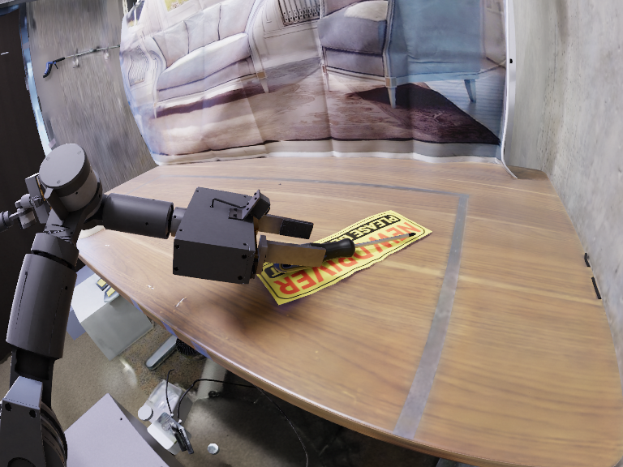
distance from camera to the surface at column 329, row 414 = 9 inches
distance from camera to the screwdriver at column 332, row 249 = 15 inches
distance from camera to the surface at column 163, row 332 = 58 inches
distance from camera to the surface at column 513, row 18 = 36 inches
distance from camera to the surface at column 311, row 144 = 34 inches
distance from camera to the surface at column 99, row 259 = 20 inches
